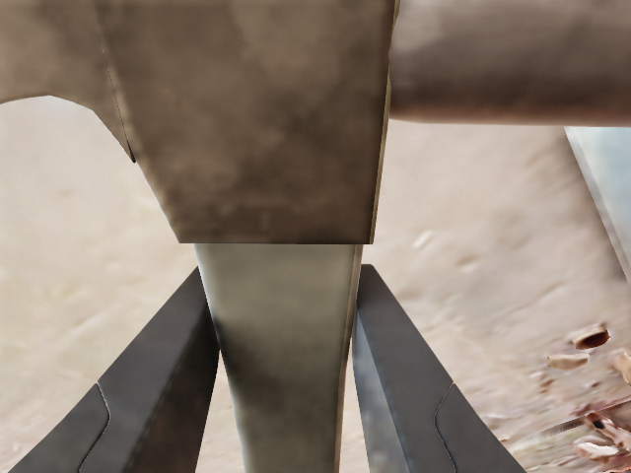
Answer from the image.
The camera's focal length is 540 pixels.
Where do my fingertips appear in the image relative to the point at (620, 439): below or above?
Above
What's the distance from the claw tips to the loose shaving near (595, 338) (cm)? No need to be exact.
17 cm
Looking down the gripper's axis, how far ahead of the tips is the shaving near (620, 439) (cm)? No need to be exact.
6 cm
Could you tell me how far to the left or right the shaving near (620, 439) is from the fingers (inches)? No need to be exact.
Right 6 in
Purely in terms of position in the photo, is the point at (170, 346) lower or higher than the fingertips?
Lower
